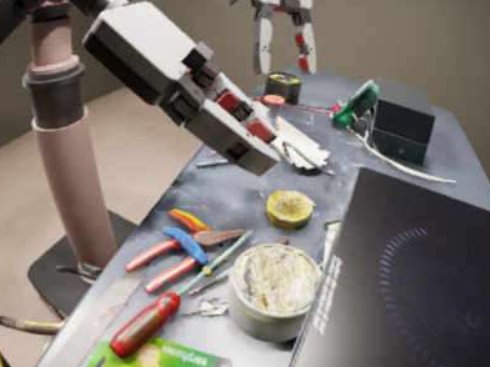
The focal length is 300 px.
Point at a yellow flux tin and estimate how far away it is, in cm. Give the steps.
Location: (295, 214)
Edges: (265, 210), (312, 210)
Apparent span = 312 - 265 = 47 px
True span ≈ 7.1 cm
Depth = focal length * true span / apparent span = 300 * 7.1 / 47 = 45.3 cm
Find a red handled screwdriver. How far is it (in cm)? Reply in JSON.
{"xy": [133, 336], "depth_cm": 23.4}
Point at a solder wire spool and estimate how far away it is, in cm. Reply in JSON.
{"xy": [273, 105], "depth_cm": 63.9}
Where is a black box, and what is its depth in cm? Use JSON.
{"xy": [394, 129], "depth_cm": 66.5}
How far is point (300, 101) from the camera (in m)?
0.90
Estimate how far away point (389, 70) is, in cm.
203.5
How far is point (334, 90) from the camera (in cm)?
105.8
